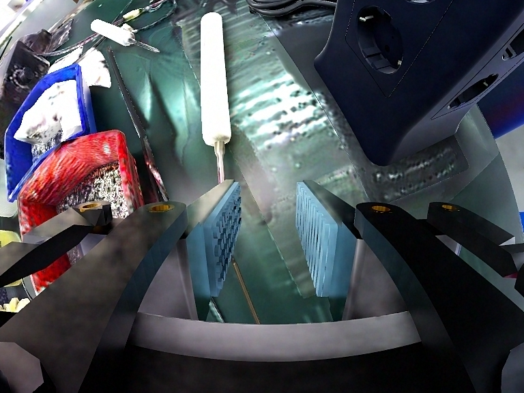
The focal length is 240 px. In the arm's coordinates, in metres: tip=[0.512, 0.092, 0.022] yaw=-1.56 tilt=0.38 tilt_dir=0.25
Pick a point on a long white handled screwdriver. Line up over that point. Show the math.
Long white handled screwdriver: pixel (221, 130)
Where the gripper would land: (274, 211)
Offset right in the picture ≈ -0.033 m
Offset up in the picture ≈ 0.051 m
Picture right, in the arm's axes = (cos(yaw), sin(yaw)) = (cos(-1.56), sin(-1.56)) = (0.011, -1.000)
Picture up, in the arm's axes = (-sin(yaw), cos(yaw)) = (1.000, 0.011)
Move = offset right × picture right + offset up × picture up = -0.033 × (0.011, -1.000) + 0.051 × (1.000, 0.011) = (0.051, 0.034) m
Goal = tip + move = (0.512, 0.092) + (0.051, 0.034) = (0.563, 0.126) m
Distance to move = √(0.051² + 0.034²) = 0.061 m
Lined up before moving (within 0.02 m)? 0.061 ≥ 0.02, so no
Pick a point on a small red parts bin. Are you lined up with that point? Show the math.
Small red parts bin: pixel (102, 144)
Where the gripper would land: (274, 211)
Offset right in the picture ≈ -0.121 m
Offset up in the picture ≈ 0.044 m
Picture right, in the arm's axes = (cos(yaw), sin(yaw)) = (cos(-1.56), sin(-1.56)) = (0.011, -1.000)
Picture up, in the arm's axes = (-sin(yaw), cos(yaw)) = (1.000, 0.011)
Move = offset right × picture right + offset up × picture up = -0.121 × (0.011, -1.000) + 0.044 × (1.000, 0.011) = (0.043, 0.121) m
Goal = tip + move = (0.512, 0.092) + (0.043, 0.121) = (0.555, 0.213) m
Distance to move = √(0.043² + 0.121²) = 0.128 m
Lined up (within 0.02 m)? 0.128 ≥ 0.02, so no
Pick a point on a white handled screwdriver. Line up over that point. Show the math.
White handled screwdriver: pixel (96, 26)
Where the gripper would land: (274, 211)
Offset right in the picture ≈ -0.220 m
Offset up in the picture ≈ 0.227 m
Picture right, in the arm's axes = (cos(yaw), sin(yaw)) = (cos(-1.56), sin(-1.56)) = (0.011, -1.000)
Picture up, in the arm's axes = (-sin(yaw), cos(yaw)) = (1.000, 0.011)
Move = offset right × picture right + offset up × picture up = -0.220 × (0.011, -1.000) + 0.227 × (1.000, 0.011) = (0.225, 0.222) m
Goal = tip + move = (0.512, 0.092) + (0.225, 0.222) = (0.737, 0.314) m
Distance to move = √(0.225² + 0.222²) = 0.316 m
Lined up before moving (within 0.02 m)? 0.316 ≥ 0.02, so no
